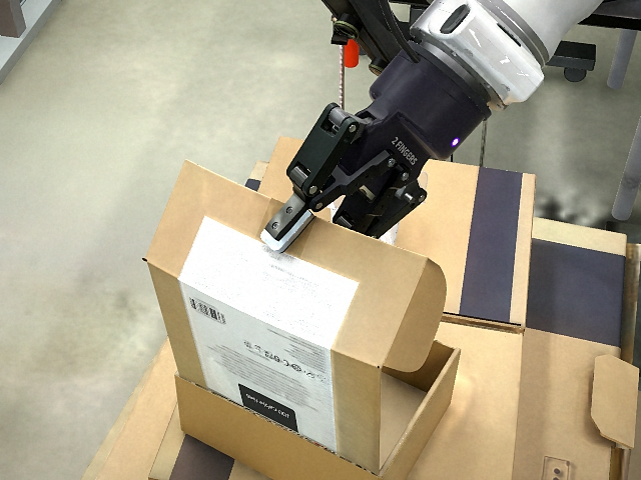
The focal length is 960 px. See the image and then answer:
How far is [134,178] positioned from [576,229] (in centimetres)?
121.9

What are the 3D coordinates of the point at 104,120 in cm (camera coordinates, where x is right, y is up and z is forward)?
(-52.5, 29.1, 233.4)

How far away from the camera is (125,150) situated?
225.6 cm

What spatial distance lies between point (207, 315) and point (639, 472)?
816mm

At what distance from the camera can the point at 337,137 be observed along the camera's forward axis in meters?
0.621

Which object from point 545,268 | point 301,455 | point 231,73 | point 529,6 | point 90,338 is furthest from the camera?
point 231,73

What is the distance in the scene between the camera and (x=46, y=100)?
2389mm

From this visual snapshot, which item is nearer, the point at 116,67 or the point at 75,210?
the point at 75,210

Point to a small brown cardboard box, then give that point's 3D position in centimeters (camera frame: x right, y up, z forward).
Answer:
(354, 347), at (2.2, -7.2, 64.2)

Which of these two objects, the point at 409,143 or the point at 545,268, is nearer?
the point at 409,143

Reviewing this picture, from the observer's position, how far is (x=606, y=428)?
101.0cm

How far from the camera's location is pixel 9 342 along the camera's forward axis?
1.859m

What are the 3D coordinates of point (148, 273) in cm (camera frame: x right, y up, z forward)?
(-35.6, -6.9, 198.4)

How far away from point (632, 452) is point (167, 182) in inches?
48.69

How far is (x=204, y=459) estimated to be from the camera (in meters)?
0.860

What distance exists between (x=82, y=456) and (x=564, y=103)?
1.431 meters

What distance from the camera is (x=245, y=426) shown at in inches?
32.03

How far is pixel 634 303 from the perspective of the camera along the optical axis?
115.1 centimetres
